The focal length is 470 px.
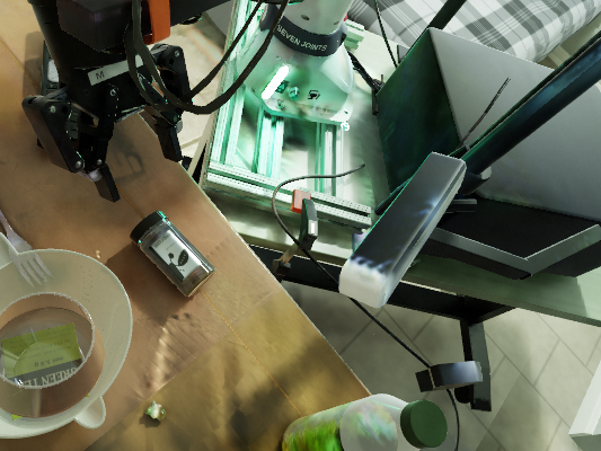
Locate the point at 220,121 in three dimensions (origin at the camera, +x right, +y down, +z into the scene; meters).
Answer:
(-0.127, -0.165, 0.739)

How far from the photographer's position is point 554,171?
2.520 ft

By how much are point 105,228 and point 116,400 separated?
0.184 metres

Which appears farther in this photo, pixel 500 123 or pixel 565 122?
pixel 565 122

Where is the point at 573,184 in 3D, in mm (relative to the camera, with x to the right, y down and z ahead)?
(440, -66, 773)

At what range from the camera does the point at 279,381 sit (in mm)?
515

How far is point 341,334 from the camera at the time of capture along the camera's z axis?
1.599 m

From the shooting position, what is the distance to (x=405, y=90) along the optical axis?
2.855 feet

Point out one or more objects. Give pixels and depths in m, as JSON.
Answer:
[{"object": "clear drinking glass", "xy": [38, 368], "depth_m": 0.417}, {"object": "marjoram jar", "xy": [185, 267], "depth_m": 0.487}]

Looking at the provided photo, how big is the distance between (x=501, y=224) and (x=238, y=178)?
41.5 cm

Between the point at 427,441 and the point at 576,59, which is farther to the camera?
the point at 576,59

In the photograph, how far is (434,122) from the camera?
0.774 m

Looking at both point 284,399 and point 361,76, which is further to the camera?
point 361,76

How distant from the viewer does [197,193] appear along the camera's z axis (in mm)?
584

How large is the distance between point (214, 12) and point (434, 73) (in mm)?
1497

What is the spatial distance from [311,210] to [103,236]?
11.72 inches

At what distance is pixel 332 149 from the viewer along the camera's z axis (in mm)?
828

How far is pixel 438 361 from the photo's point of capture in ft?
5.612
